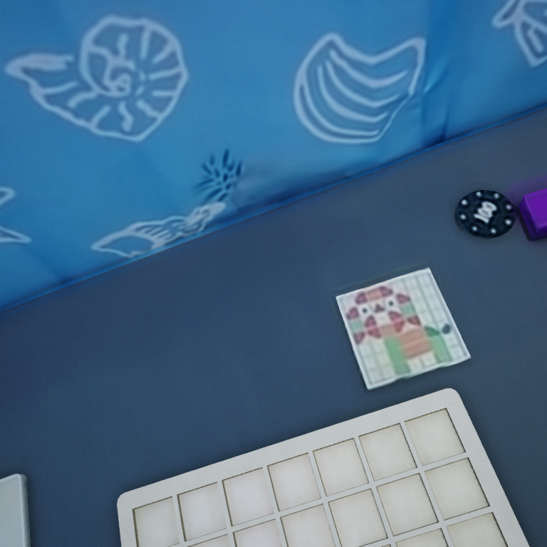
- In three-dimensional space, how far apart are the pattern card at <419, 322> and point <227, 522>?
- 0.170 metres
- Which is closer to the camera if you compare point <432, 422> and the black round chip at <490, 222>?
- point <432, 422>
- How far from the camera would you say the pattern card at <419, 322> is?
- 0.318 metres
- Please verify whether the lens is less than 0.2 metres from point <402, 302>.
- no
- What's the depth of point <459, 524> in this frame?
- 0.265 metres
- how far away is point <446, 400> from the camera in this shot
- 0.292 metres
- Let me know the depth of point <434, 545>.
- 0.263 metres
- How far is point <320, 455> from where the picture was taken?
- 0.293 metres
